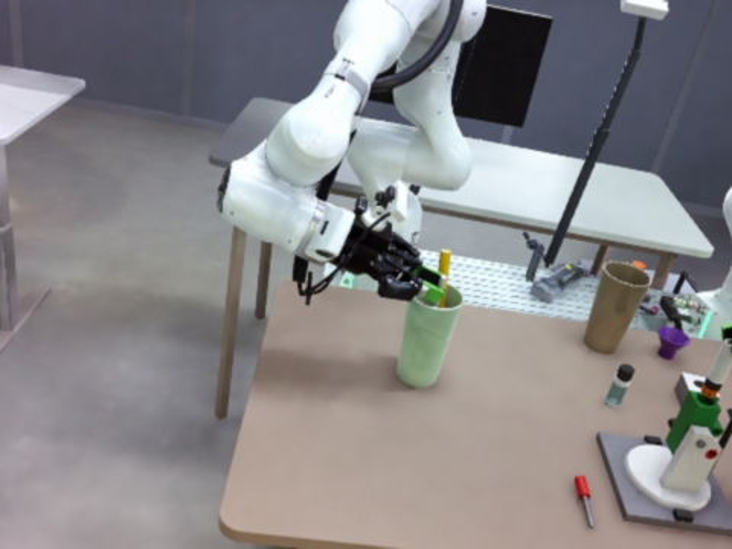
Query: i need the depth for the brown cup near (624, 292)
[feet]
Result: 4.2
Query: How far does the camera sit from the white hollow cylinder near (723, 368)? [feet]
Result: 3.1
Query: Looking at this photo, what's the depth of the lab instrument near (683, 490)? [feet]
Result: 3.4
